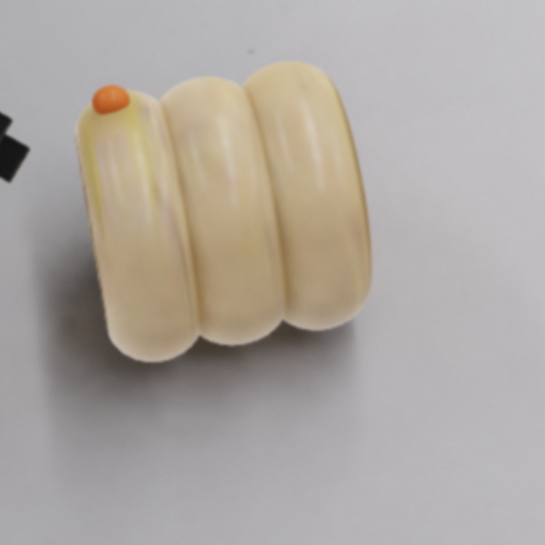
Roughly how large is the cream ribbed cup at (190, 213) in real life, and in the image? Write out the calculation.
Real span ≈ 10.0 cm
Edges: (90, 230), (363, 185)
Apparent span = sqrt((363 - 90)^2 + (230 - 185)^2) = 277 px
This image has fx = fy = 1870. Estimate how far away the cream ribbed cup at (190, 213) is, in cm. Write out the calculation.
Distance from the camera = focal length * real span / apparent span = 1870 * 10.0 / 277 = 67.5 cm
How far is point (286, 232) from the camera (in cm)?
67.7
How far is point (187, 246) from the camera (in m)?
0.671
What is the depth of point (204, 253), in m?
0.671
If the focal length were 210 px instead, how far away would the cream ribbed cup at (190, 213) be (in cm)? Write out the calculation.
Distance from the camera = focal length * real span / apparent span = 210 * 10.0 / 277 = 7.6 cm
